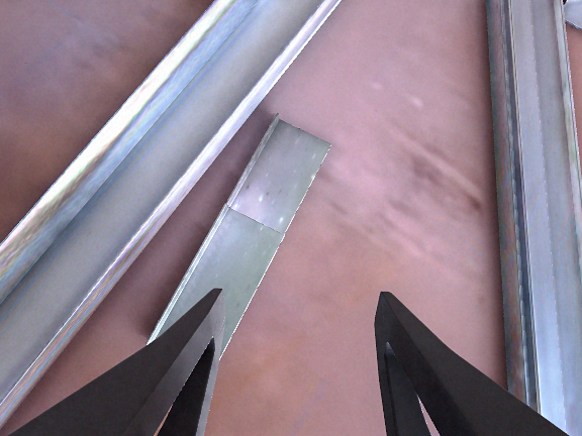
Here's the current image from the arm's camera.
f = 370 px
### the depth at the grey metal channel @ (560, 315), in cm?
18.5 centimetres

### Does the long silver channel @ (96, 236) fall at a range of less than 10 centimetres from the camera? True or false?
False

### Find the real distance, not the image one, between the long silver channel @ (96, 236) and the grey metal channel @ (560, 315). In cm, please.
23.5 centimetres

### From where the camera is, is pixel (500, 389) the more distant one compared to pixel (233, 285)? True or false?
False

### Depth to pixel (263, 127), please. In cm, please.
20.5 centimetres

